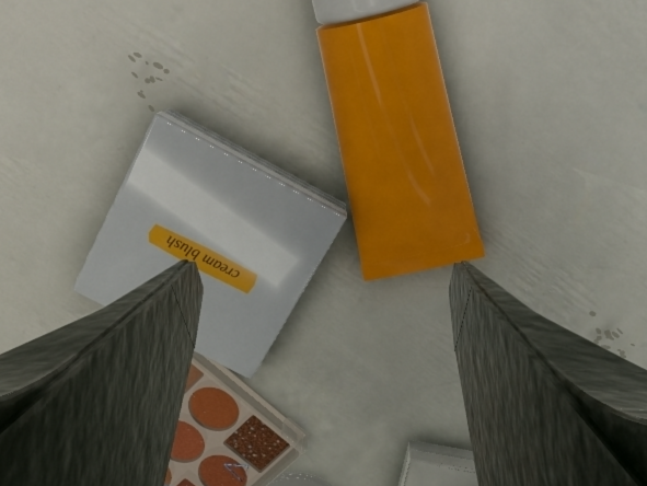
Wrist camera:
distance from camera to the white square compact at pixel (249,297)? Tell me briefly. Around 24.3 cm.
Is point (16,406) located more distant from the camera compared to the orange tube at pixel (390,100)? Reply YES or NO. NO
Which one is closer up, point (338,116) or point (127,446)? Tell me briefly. Point (127,446), it seems.
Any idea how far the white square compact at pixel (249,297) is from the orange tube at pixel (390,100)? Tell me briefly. Roughly 8.4 cm.
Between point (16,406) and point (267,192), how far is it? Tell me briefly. Straight line: 15.8 cm.
